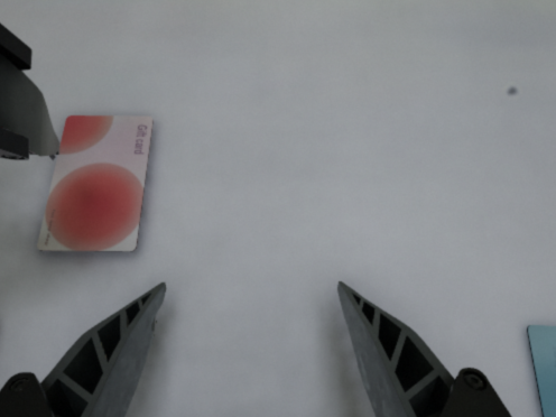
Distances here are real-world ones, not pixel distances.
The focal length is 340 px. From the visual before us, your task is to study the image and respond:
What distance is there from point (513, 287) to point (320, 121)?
0.142 metres

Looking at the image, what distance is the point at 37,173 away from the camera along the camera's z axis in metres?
0.196

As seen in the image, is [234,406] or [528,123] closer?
[234,406]

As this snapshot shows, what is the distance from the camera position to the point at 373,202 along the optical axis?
20.0 centimetres

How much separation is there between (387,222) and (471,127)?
0.087m

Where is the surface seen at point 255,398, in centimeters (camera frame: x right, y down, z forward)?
(-1.2, 9.2, 16.1)

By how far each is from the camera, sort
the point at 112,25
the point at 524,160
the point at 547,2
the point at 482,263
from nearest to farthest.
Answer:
the point at 482,263, the point at 524,160, the point at 112,25, the point at 547,2

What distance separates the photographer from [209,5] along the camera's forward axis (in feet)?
0.812

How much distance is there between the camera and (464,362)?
17.3 cm

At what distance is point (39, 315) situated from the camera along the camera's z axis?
0.554ft

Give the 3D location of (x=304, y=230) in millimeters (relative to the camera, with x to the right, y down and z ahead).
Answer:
(14, 12, 192)

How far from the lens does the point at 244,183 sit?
0.657 ft

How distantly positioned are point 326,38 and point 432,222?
0.144 metres

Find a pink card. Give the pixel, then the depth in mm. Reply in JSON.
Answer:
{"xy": [91, 151], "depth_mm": 197}

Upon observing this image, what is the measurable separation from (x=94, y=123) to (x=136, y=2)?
0.350 feet

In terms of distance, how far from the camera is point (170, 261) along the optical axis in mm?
182

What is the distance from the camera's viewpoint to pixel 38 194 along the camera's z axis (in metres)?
0.192

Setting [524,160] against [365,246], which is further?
[524,160]
